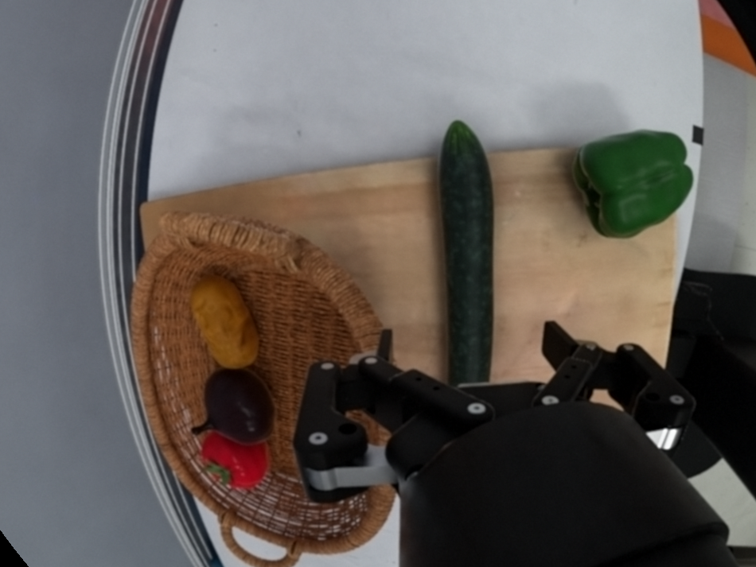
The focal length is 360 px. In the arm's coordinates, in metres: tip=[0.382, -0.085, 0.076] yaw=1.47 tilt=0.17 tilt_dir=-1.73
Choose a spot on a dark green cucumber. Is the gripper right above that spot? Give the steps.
Dark green cucumber: pixel (464, 311)
Spot straight below the gripper: (467, 306)
Gap right in the image ≈ -0.003 m
Gap up in the image ≈ -0.003 m
Image right, in the arm's axes = (cos(yaw), sin(yaw)) = (cos(1.47), sin(1.47)) = (0.101, 0.995)
Image up, in the arm's axes = (-sin(yaw), cos(yaw)) = (-0.995, 0.101)
Move = gap right × image right + gap up × image up = -0.003 × (0.101, 0.995) + (-0.003) × (-0.995, 0.101) = (0.003, -0.003) m
Goal = tip + move = (0.382, -0.085) + (0.003, -0.003) = (0.385, -0.088) m
Distance to move = √(0.003² + (-0.003)²) = 0.004 m
Lined up (within 0.02 m)? 0.004 < 0.02, so yes
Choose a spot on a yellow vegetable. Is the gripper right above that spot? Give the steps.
Yellow vegetable: pixel (231, 336)
Spot straight below the gripper: (467, 306)
Gap right in the image ≈ -0.203 m
Gap up in the image ≈ -0.041 m
Image right, in the arm's axes = (cos(yaw), sin(yaw)) = (cos(1.47), sin(1.47)) = (0.101, 0.995)
Image up, in the arm's axes = (-sin(yaw), cos(yaw)) = (-0.995, 0.101)
Move = gap right × image right + gap up × image up = -0.203 × (0.101, 0.995) + (-0.041) × (-0.995, 0.101) = (0.020, -0.206) m
Goal = tip + move = (0.382, -0.085) + (0.020, -0.206) = (0.402, -0.291) m
Distance to move = √(0.020² + (-0.206)²) = 0.207 m
Lined up (within 0.02 m)? 0.207 ≥ 0.02, so no
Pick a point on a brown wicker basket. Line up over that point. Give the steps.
Brown wicker basket: pixel (281, 248)
Spot straight below the gripper: (467, 306)
Gap right in the image ≈ -0.111 m
Gap up in the image ≈ 0.051 m
Image right, in the arm's axes = (cos(yaw), sin(yaw)) = (cos(1.47), sin(1.47)) = (0.101, 0.995)
Image up, in the arm's axes = (-sin(yaw), cos(yaw)) = (-0.995, 0.101)
Move = gap right × image right + gap up × image up = -0.111 × (0.101, 0.995) + 0.051 × (-0.995, 0.101) = (-0.062, -0.105) m
Goal = tip + move = (0.382, -0.085) + (-0.062, -0.105) = (0.320, -0.190) m
Distance to move = √((-0.062)² + (-0.105)²) = 0.122 m
Lined up to begin with (within 0.02 m)? 0.122 ≥ 0.02, so no
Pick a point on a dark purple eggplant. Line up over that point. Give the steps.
Dark purple eggplant: pixel (235, 403)
Spot straight below the gripper: (467, 306)
Gap right in the image ≈ -0.199 m
Gap up in the image ≈ -0.101 m
Image right, in the arm's axes = (cos(yaw), sin(yaw)) = (cos(1.47), sin(1.47)) = (0.101, 0.995)
Image up, in the arm's axes = (-sin(yaw), cos(yaw)) = (-0.995, 0.101)
Move = gap right × image right + gap up × image up = -0.199 × (0.101, 0.995) + (-0.101) × (-0.995, 0.101) = (0.080, -0.208) m
Goal = tip + move = (0.382, -0.085) + (0.080, -0.208) = (0.462, -0.293) m
Distance to move = √(0.080² + (-0.208)²) = 0.223 m
Lined up to begin with (within 0.02 m)? 0.223 ≥ 0.02, so no
